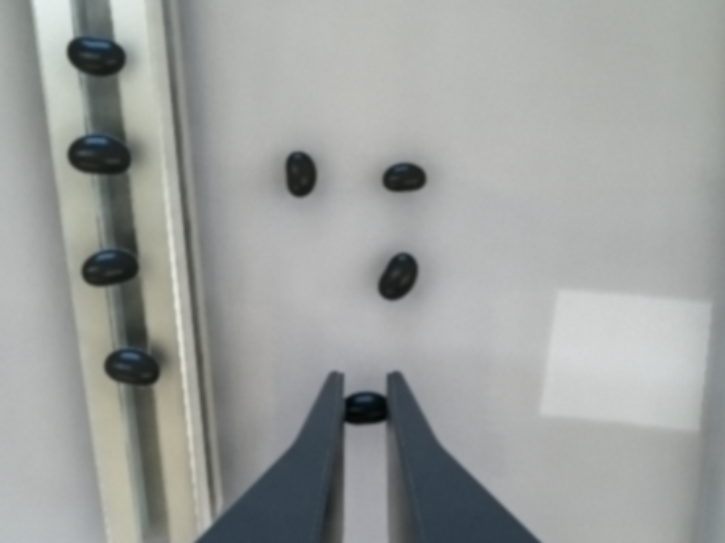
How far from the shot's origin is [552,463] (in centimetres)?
19.1

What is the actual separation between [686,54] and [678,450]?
0.082 m

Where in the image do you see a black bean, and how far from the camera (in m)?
[87,157], 0.146 m

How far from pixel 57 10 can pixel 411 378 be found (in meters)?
0.097

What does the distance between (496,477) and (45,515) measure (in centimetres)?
10.0

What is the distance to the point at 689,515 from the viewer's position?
0.633 ft

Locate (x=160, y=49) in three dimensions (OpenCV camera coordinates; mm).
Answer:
(-34, -37, 150)

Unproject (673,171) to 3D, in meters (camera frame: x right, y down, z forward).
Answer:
(0.059, -0.019, 0.171)

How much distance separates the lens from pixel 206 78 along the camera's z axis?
0.168 meters

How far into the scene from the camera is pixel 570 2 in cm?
16.2

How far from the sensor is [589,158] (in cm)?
17.1

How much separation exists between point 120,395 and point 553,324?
8.6 centimetres

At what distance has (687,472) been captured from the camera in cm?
19.0

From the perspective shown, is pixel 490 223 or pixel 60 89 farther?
pixel 490 223

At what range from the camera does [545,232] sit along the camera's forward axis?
0.576ft

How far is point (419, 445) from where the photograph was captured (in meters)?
0.136

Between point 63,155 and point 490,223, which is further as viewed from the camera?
point 490,223

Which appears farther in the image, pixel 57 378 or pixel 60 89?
pixel 57 378
